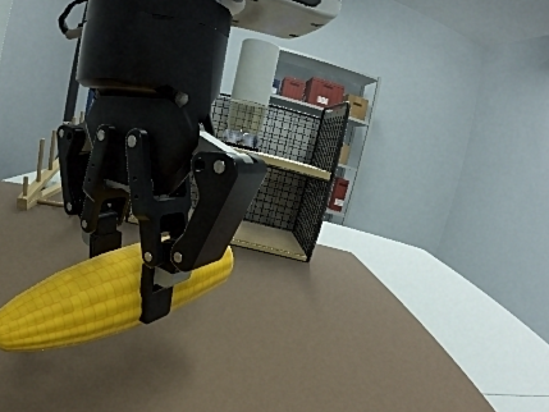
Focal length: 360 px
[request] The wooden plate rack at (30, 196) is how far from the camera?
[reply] 47.3 centimetres.
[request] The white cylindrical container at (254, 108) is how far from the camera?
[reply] 57.6 centimetres.
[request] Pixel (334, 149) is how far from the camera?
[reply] 59.2 centimetres.
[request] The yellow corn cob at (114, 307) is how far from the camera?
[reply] 16.1 centimetres.
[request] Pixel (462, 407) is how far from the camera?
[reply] 27.8 centimetres.
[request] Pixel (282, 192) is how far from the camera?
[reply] 72.4 centimetres.
